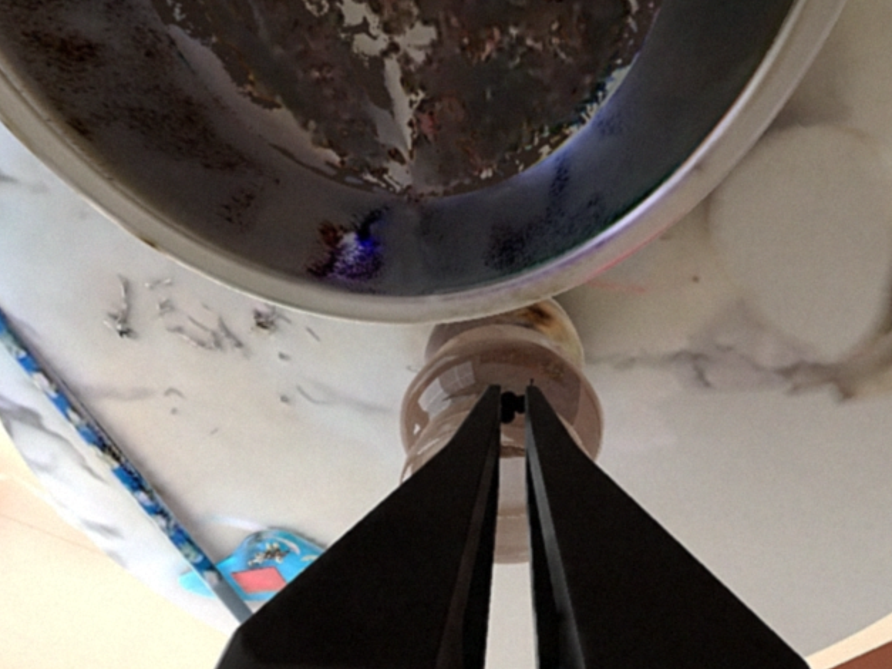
camera to the pink fly swatter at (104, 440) distance pls
(Unit: centimeters) Just the number. -> 29.9
In which lateral direction, left or right, does the pink fly swatter sit relative to the gripper? -> left
